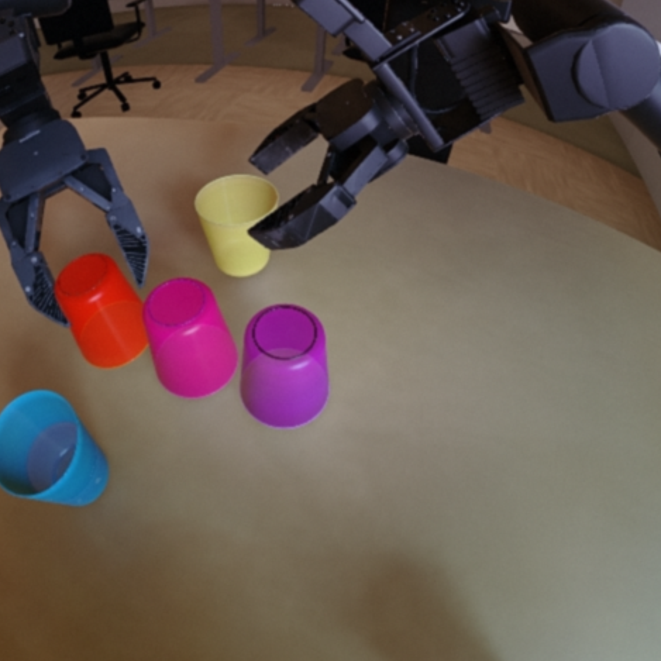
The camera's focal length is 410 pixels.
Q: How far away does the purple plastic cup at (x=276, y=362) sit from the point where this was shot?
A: 270 mm
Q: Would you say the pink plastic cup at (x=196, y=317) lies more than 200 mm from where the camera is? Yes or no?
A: Yes
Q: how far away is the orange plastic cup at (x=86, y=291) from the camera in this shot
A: 274 mm
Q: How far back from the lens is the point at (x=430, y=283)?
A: 439 mm
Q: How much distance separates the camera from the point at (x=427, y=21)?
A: 237 mm
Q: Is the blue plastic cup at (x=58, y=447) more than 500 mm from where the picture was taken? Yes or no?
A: No
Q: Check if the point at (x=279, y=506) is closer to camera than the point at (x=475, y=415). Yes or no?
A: Yes
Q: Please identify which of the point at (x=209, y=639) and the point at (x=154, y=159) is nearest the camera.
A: The point at (x=209, y=639)
